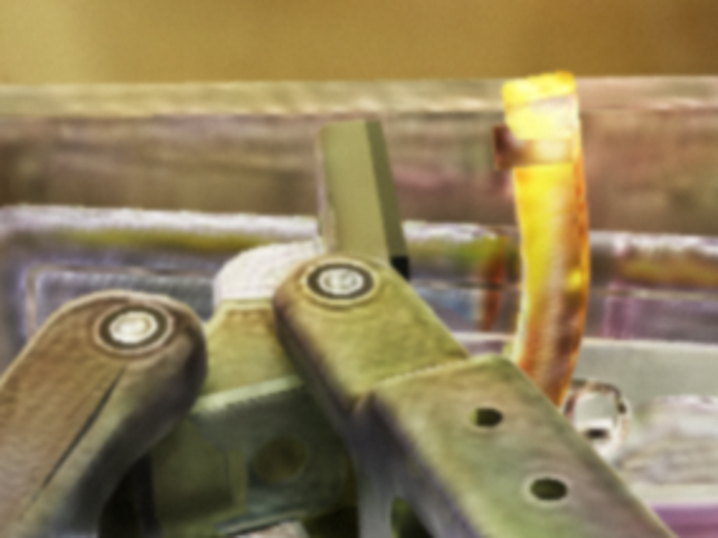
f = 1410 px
Point (62, 508) lies at roughly ten centimetres from the camera.
Seen from the camera, of point (402, 506) and point (227, 343) the further one is point (227, 343).
In this image, the depth of point (41, 242) is roughly twenty-one centimetres.
